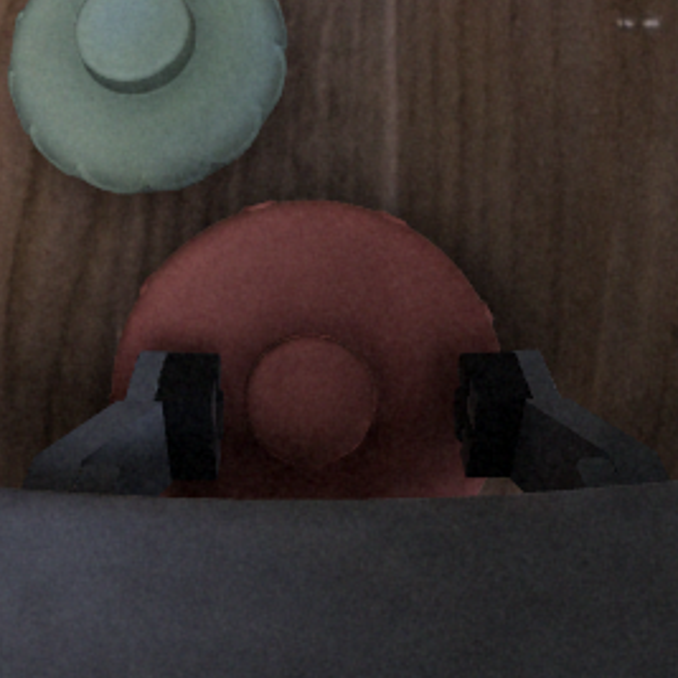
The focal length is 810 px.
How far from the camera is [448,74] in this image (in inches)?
7.39

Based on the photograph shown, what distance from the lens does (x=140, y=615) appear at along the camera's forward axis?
0.08m

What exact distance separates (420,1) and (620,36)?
0.05 m

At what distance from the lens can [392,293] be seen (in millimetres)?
168

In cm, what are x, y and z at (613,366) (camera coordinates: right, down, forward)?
(6.6, 0.8, 18.8)

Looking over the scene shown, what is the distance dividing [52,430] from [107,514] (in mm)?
94

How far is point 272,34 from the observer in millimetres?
170

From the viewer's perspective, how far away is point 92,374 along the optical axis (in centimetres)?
18.2

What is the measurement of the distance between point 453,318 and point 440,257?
0.53 inches

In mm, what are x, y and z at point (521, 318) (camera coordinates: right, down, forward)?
(43, -4, 187)

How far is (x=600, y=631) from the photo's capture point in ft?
0.27

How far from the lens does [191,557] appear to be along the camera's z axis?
0.09 m

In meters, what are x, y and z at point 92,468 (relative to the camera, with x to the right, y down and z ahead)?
(-0.035, 0.019, 0.114)

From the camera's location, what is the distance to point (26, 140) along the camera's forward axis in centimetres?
18.2

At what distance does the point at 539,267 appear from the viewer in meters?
0.19
